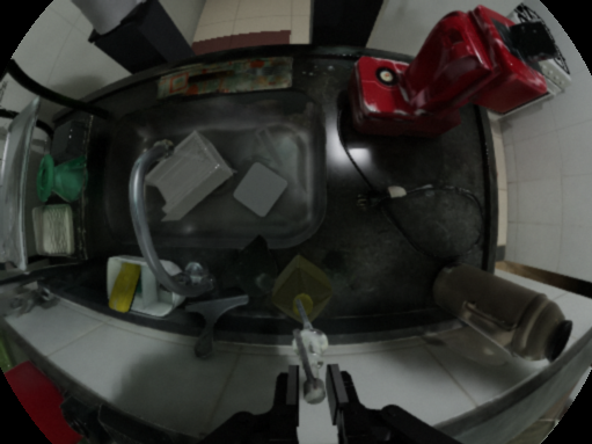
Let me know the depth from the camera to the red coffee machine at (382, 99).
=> Roughly 29.5 cm.
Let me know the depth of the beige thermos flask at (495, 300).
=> Roughly 22.8 cm.
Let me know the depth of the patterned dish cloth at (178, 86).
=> Roughly 39.6 cm.
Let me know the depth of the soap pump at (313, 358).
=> Roughly 13.7 cm.
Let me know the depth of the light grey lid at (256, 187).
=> Roughly 54.5 cm.
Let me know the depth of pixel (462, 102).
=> Roughly 22.8 cm.
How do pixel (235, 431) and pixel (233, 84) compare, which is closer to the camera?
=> Pixel (235, 431).
